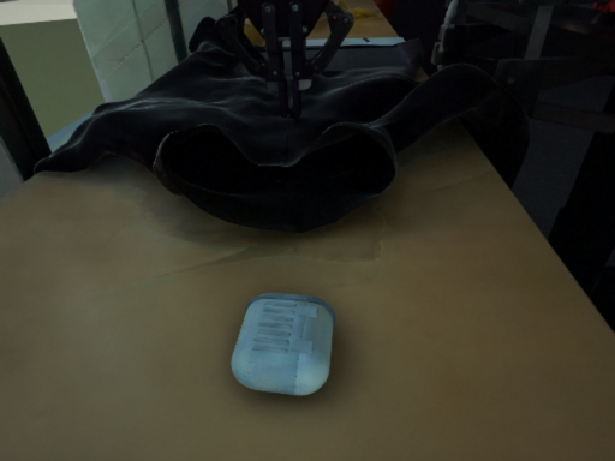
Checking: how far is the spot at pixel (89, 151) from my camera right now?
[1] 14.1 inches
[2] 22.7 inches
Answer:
1
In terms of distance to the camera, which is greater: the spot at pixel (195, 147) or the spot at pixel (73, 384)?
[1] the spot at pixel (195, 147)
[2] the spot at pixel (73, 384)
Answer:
1
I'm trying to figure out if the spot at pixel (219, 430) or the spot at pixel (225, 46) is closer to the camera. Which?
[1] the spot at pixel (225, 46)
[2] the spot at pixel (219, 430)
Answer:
2
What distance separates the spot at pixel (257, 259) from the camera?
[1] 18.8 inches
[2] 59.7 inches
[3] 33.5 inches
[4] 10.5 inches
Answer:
4
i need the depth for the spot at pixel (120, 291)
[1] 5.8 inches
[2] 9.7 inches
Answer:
2
